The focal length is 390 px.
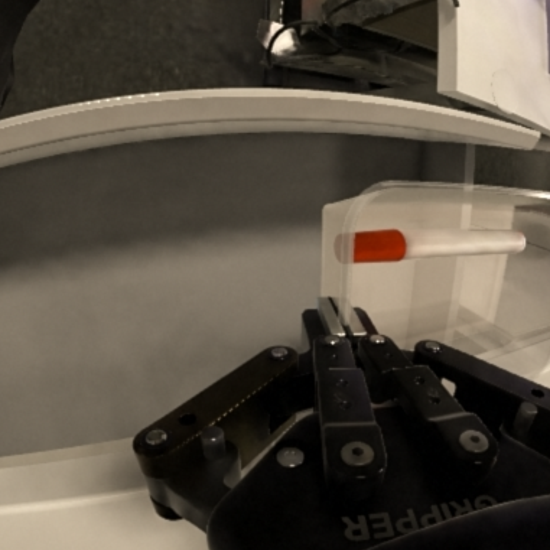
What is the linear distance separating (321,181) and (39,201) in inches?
10.00

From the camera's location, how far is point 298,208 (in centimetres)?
36.6

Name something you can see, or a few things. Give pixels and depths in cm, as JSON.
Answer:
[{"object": "red-capped clear cylinder", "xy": [451, 241], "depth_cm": 18.3}]

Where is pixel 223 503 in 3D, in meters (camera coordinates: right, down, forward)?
(-0.010, 0.044, 0.066)

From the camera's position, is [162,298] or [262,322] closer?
[162,298]

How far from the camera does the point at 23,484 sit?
0.17 meters

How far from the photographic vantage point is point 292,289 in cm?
38.9

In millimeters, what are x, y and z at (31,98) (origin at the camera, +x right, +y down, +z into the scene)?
(-604, -474, 792)

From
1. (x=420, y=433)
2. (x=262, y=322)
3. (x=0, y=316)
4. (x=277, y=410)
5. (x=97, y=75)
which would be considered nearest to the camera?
(x=420, y=433)

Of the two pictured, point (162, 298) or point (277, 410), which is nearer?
point (277, 410)

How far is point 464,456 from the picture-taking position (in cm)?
6.4

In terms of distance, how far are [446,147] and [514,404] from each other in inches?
12.94

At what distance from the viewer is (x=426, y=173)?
0.39 m

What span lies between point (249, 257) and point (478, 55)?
323 mm

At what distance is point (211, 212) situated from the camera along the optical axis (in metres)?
0.34

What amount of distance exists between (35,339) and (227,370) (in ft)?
0.65

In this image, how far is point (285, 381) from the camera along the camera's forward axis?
0.11 m

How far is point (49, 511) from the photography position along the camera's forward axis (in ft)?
0.52
